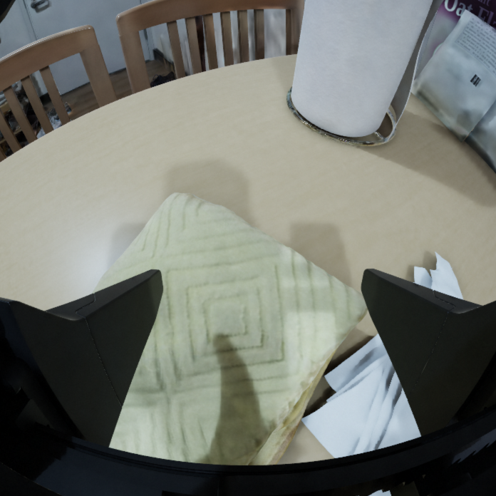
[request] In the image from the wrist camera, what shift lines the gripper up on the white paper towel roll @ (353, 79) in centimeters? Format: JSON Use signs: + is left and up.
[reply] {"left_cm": -10.1, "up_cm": 13.2}
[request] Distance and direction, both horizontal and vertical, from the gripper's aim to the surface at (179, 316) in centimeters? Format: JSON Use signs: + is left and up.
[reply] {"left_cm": 4.5, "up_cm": -3.3}
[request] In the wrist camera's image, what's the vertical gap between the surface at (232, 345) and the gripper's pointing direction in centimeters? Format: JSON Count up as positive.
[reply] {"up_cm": -4.9}
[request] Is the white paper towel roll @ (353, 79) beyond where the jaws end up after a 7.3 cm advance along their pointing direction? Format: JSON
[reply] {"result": true}
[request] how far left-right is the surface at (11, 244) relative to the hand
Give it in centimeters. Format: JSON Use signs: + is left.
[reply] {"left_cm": 26.1}
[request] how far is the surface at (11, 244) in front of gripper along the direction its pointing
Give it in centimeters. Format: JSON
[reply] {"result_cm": 10.1}
